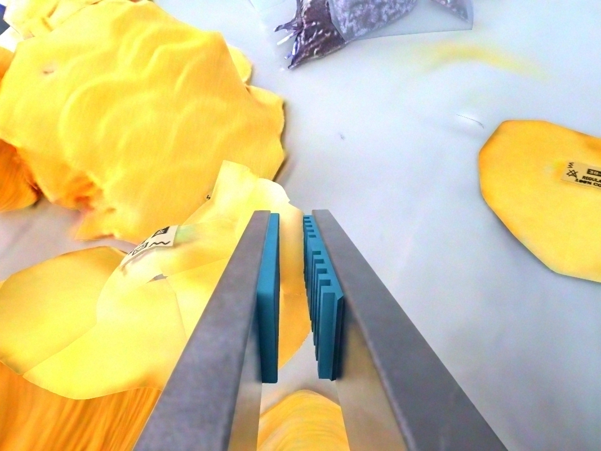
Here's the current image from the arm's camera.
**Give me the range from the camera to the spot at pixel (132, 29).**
Around 227 mm

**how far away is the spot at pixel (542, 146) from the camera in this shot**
Around 301 mm

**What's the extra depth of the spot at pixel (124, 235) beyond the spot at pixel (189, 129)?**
Around 43 mm

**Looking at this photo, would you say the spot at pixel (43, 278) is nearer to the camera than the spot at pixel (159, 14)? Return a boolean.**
True

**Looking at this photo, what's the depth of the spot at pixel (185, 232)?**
Around 134 mm

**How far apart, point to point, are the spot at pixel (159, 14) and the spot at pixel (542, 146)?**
Around 461 mm

